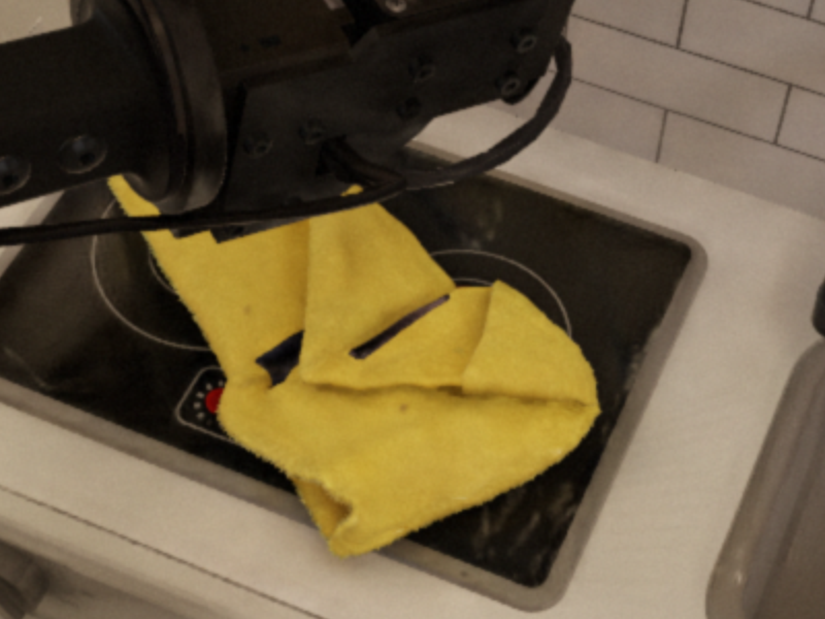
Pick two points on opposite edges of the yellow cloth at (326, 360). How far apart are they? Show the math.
True size ~ 12.5 cm
Edges: (218, 408), (504, 284)
Size in the image = sqrt((504 - 218)**2 + (408 - 284)**2) = 312 px
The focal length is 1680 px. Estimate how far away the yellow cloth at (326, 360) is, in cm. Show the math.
Depth = focal length * true size / size in the image = 1680 * 12.5 / 312 = 67.3 cm
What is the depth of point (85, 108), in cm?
28.4
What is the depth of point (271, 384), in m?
0.68
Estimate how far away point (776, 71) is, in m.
0.70
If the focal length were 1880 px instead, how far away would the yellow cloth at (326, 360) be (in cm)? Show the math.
Depth = focal length * true size / size in the image = 1880 * 12.5 / 312 = 75.3 cm
